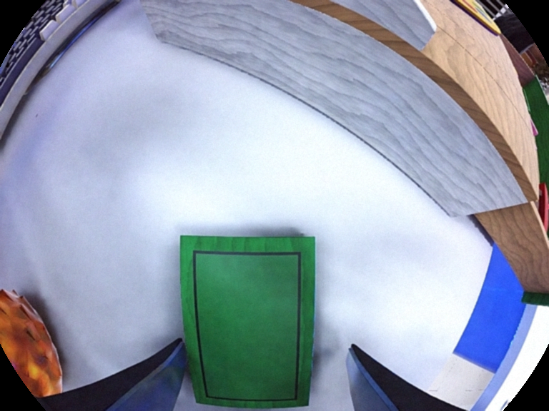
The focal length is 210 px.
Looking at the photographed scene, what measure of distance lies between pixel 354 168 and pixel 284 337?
7.3 cm

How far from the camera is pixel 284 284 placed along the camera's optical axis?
6.6cm

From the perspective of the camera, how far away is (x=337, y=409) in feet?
0.221

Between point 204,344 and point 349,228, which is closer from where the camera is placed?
point 204,344

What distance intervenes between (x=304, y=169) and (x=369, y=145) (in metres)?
0.035

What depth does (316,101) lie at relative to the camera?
0.279ft

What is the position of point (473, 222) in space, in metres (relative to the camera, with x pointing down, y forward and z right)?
(0.010, 0.087, 0.119)

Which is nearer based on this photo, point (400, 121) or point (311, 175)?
point (400, 121)

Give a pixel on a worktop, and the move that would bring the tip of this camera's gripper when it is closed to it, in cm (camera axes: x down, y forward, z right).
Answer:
(230,306), offset (-2.4, -0.4, -1.1)

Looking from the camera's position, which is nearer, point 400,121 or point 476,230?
point 400,121

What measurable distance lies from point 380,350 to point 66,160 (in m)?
0.199

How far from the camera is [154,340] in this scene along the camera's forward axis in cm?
7.0

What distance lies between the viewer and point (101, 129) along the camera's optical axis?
85mm

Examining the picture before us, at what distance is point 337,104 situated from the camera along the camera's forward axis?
0.079 m

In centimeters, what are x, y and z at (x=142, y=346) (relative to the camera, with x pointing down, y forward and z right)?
(6.5, 6.9, -6.1)

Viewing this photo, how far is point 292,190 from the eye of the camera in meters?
0.084

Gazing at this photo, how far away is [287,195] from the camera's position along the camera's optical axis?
8.4 centimetres

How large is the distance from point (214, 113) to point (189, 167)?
1.10 inches
